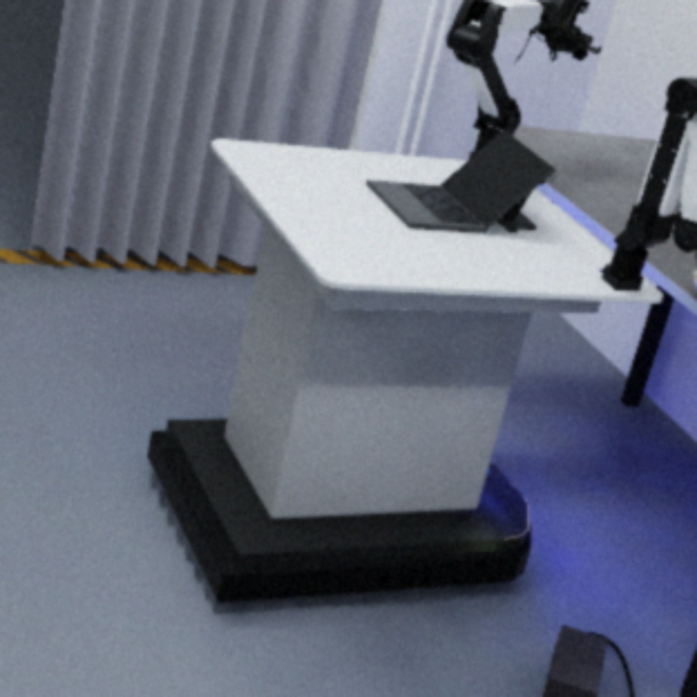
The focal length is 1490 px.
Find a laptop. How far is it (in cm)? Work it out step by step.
Location: (505, 184)
Opposite edges: (398, 216), (547, 163)
Size in the image = √((547 - 398)² + (216 - 163)²) = 158 px
Real size ≈ 32.6 cm
Depth = focal length · real size / size in the image = 1490 · 32.6 / 158 = 307.4 cm
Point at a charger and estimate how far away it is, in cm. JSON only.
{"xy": [575, 666], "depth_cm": 285.6}
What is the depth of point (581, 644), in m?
2.93
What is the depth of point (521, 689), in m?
2.85
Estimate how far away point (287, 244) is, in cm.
278.7
